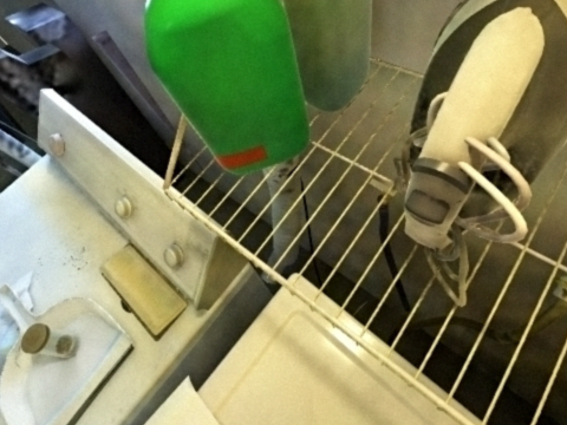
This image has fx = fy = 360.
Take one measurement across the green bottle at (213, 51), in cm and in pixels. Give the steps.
Real size: about 11.6 cm
Edges: (153, 71), (289, 26)
Apparent size = sqrt((289 - 153)^2 + (71 - 26)^2) = 143 px
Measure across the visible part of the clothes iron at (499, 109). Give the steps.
Real size: about 10.2 cm
Edges: (426, 70), (564, 144)
Apparent size = sqrt((564 - 426)^2 + (144 - 70)^2) = 157 px
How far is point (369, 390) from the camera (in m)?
0.526
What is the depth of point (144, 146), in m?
1.786
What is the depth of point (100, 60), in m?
1.532
